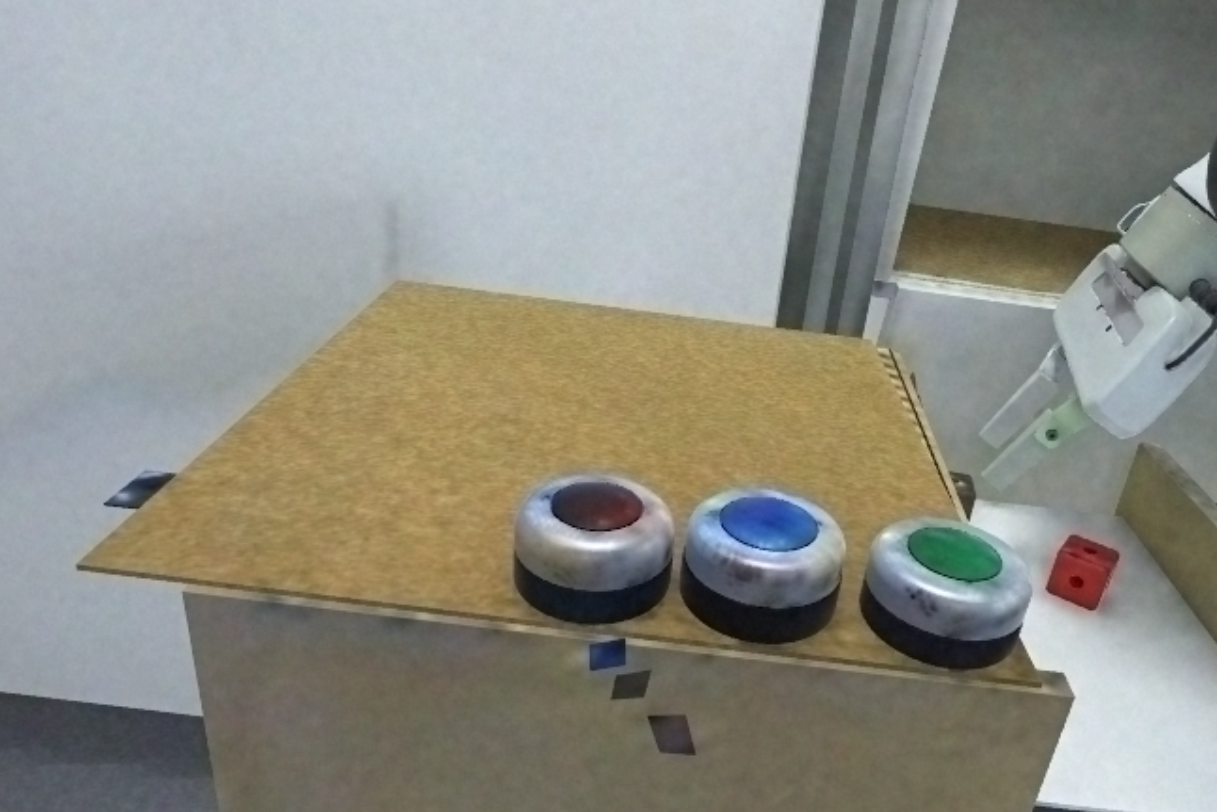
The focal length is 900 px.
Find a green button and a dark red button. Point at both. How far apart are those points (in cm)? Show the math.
Green button: at (952, 552), depth ≈ 39.3 cm
Dark red button: at (569, 507), depth ≈ 38.9 cm
Gap in the image plane ≈ 16.7 cm
Depth gap = 39.3 - 38.9 = 0.4 cm
Straight-line distance = sqrt(gap in the image plane^2 + depth gap^2) = sqrt(16.7^2 + 0.4^2) = 16.7 cm
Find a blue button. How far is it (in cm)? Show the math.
Location: (771, 535)
Opposite edges: (721, 514), (815, 533)
Span in pixels = sqrt((815 - 721)^2 + (533 - 514)^2) = 96 px
Physical span ≈ 4.2 cm
Distance = focal length * physical span / span in pixels = 900 * 4.2 / 96 = 39.4 cm
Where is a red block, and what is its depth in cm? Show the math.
Location: (1093, 566)
Opposite edges: (1070, 602), (1094, 541)
Span in pixels = sqrt((1094 - 1070)^2 + (602 - 541)^2) = 66 px
Physical span ≈ 4.6 cm
Distance = focal length * physical span / span in pixels = 900 * 4.6 / 66 = 62.7 cm
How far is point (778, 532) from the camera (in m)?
0.388
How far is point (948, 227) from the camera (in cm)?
99.2
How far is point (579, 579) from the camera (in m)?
0.371
